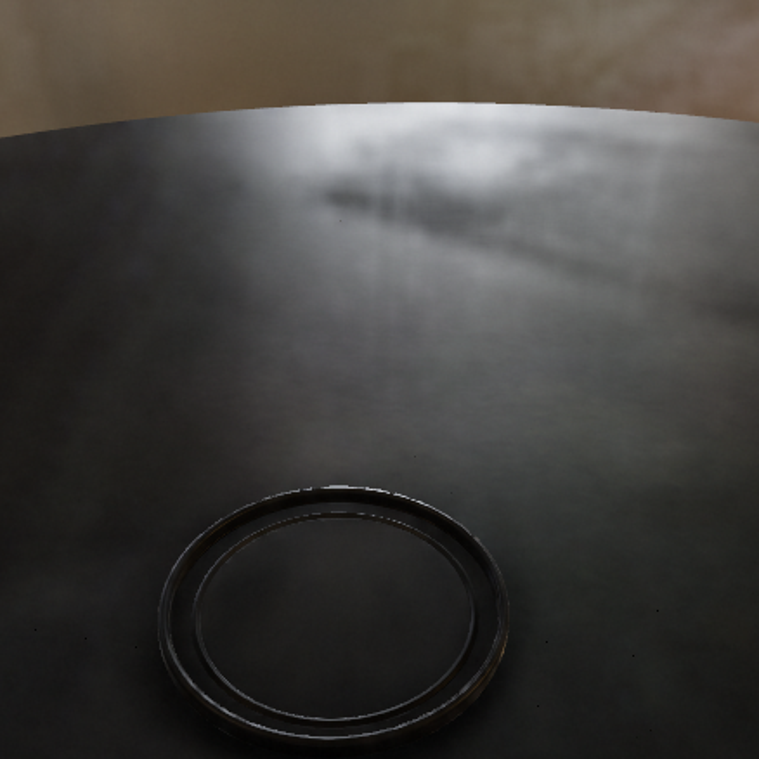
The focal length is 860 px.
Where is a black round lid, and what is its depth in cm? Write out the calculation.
Position in the image: (281, 591)
Endpoints: (157, 622), (509, 622)
Span in the image = 509 - 157 = 352 px
True span: about 8.1 cm
Depth = focal length * true span / span in the image = 860 * 8.1 / 352 = 19.8 cm
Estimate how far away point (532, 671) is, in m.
0.195
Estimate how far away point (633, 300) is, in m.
0.357
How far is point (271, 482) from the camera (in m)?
0.243
